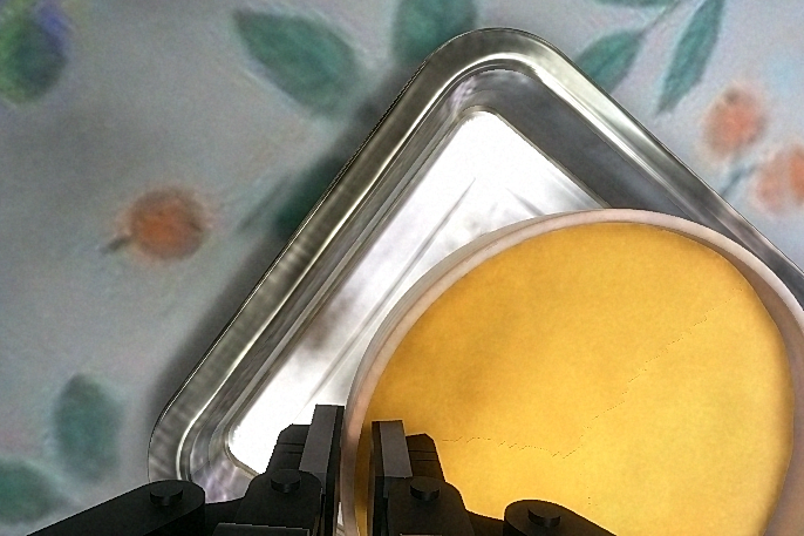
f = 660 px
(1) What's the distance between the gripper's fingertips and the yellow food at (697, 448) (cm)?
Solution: 8.5
